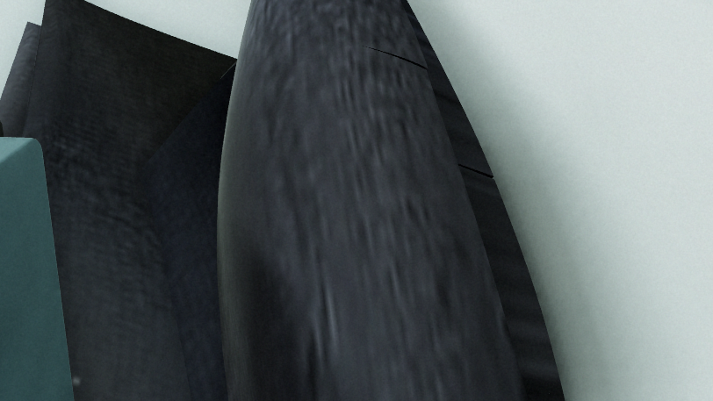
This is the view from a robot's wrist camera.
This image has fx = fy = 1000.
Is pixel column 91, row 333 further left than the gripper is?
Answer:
yes
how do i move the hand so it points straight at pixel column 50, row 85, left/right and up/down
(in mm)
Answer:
42 to the left, 7 up
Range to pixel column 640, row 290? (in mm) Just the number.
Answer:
122
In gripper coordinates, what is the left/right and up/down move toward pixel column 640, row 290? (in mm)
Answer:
27 to the right, 18 down
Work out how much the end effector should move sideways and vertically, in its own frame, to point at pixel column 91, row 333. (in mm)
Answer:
34 to the left, 13 down
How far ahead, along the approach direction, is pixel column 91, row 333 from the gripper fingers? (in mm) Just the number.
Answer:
27
